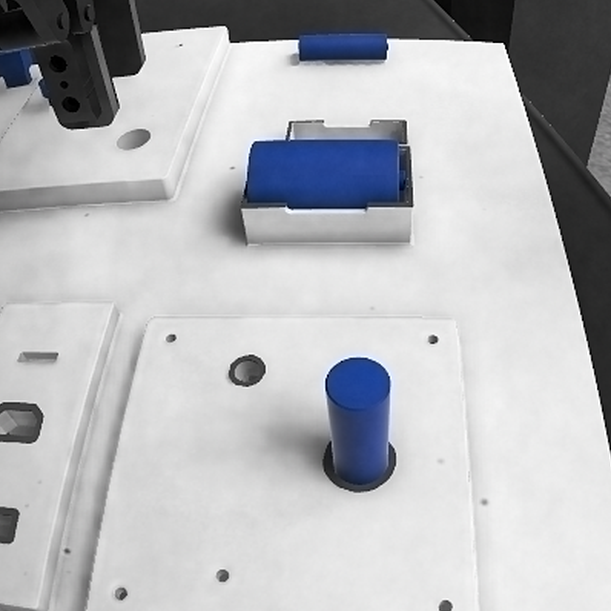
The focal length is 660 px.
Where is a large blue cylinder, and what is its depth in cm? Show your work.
Position in the image: (321, 165)
Opposite edges: (247, 175), (404, 175)
Size in pixels = 404 − 247 = 157 px
True size ≈ 6.1 cm
Depth = focal length × true size ÷ size in pixels = 660 × 6.1 ÷ 157 = 25.6 cm
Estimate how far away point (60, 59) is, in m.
0.18
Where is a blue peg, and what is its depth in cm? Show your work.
Position in the image: (356, 413)
Opposite edges: (328, 421), (389, 421)
Size in pixels = 389 − 328 = 61 px
True size ≈ 1.6 cm
Depth = focal length × true size ÷ size in pixels = 660 × 1.6 ÷ 61 = 17.3 cm
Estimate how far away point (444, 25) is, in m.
0.40
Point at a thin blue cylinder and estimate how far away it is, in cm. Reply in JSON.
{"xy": [338, 43], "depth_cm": 33.9}
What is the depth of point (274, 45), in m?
0.36
